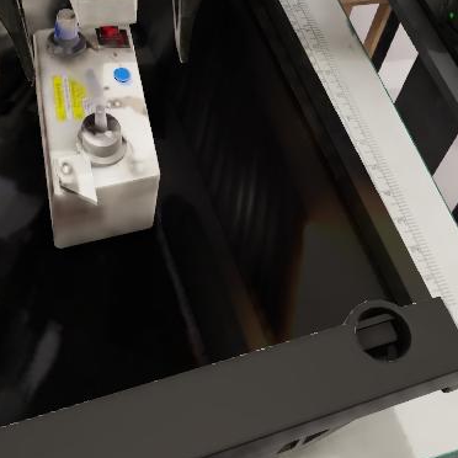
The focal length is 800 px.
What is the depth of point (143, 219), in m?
0.52
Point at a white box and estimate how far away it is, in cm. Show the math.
Position in the image: (117, 143)
Opposite edges: (40, 131), (148, 118)
Size in the image = √((148 − 40)² + (131 − 118)²) = 109 px
Real size ≈ 7.0 cm
Depth = focal length × real size / size in the image = 800 × 7.0 / 109 = 51.4 cm
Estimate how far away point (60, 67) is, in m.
0.52
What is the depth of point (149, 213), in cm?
51.8
